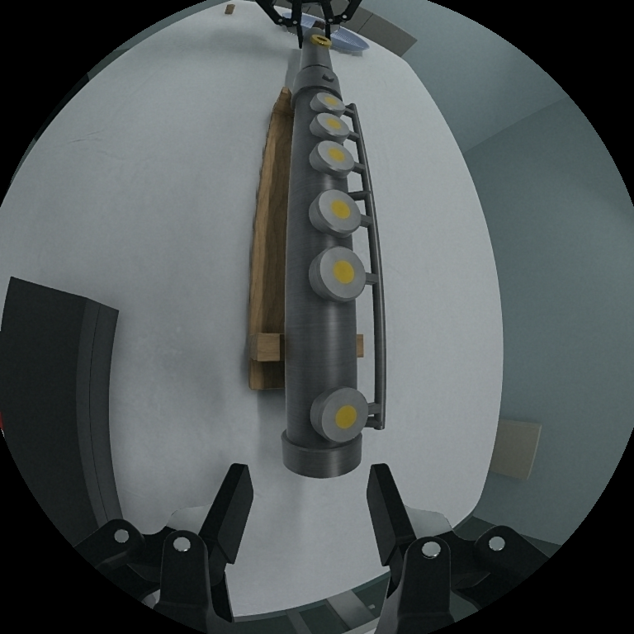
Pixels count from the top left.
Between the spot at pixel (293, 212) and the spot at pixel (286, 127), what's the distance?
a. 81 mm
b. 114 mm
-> b
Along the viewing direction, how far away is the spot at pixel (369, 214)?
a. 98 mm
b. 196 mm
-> a
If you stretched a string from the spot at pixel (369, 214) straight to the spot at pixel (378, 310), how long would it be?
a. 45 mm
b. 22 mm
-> a
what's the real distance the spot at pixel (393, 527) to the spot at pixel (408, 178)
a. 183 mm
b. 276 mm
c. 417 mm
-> b
